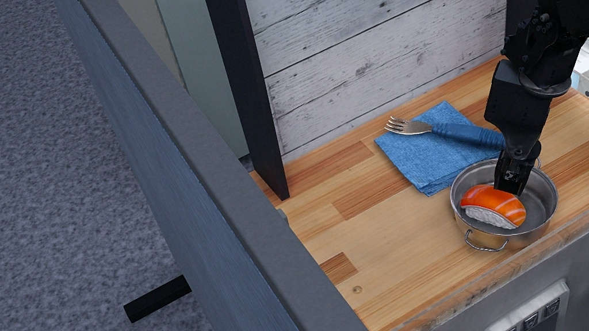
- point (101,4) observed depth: 56 centimeters.
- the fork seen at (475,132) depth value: 74 centimeters.
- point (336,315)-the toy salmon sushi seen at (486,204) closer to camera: Point (336,315).
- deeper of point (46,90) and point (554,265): Point (46,90).
